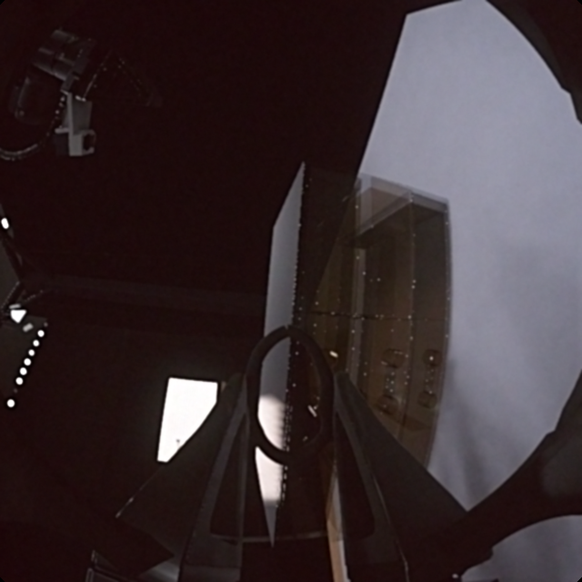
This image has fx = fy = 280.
Let me know the depth of the black ring at (252, 372). [cm] I'd estimate 9.8 centimetres.
depth check: point (139, 199) beyond point (214, 238)? No
is point (20, 308) further away than 40 centimetres from cam Yes
How far would I have to move to get from point (139, 199) to point (523, 505) in a straight line in cm? About 133.7 centimetres apart.
